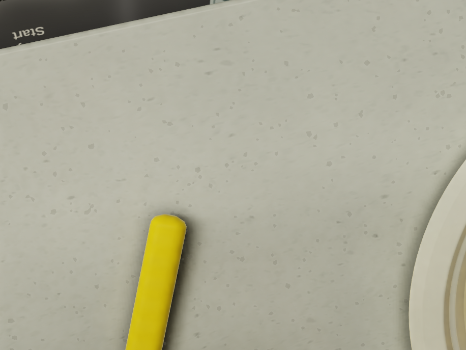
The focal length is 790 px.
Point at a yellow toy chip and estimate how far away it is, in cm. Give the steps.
Position in the image: (157, 289)
Edges: (137, 286), (173, 293)
Size in the image = sqrt((173 - 137)**2 + (293 - 286)**2) = 37 px
Real size ~ 1.2 cm
Distance = focal length * real size / size in the image = 790 * 1.2 / 37 = 25.6 cm
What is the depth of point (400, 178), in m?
0.286
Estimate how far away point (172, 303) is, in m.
0.284
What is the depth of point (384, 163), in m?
0.284
